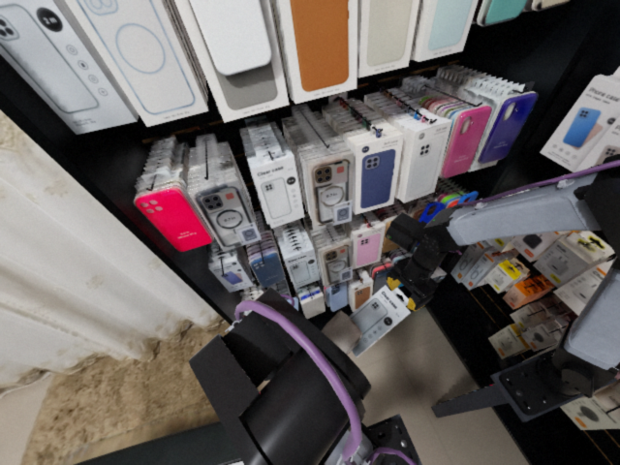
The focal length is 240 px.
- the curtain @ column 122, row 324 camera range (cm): 113
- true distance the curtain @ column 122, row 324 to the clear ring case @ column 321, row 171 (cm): 124
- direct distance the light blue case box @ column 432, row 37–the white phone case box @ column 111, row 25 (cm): 43
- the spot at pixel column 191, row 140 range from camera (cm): 61
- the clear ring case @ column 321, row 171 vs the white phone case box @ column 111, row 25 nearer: white phone case box
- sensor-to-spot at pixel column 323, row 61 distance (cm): 35
